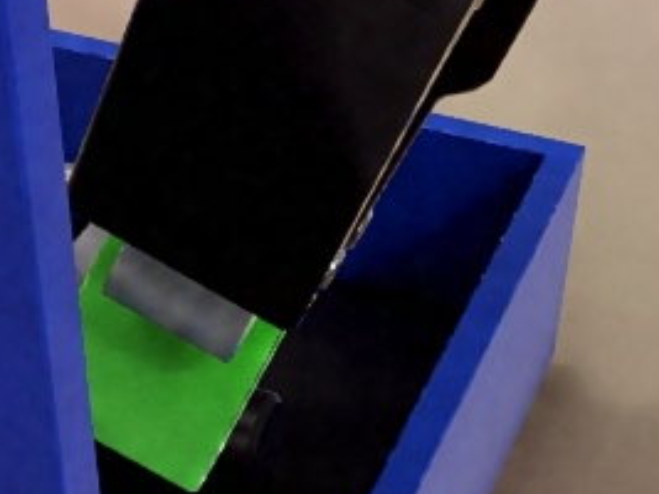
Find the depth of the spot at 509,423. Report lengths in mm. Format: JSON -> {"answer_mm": 378}
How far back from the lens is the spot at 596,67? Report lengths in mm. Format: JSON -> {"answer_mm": 496}
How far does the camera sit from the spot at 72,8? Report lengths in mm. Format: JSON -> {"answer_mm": 498}
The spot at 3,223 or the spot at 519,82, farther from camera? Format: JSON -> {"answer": "spot at 519,82"}
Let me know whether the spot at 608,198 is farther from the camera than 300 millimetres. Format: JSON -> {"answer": true}
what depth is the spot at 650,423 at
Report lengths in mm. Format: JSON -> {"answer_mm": 397}
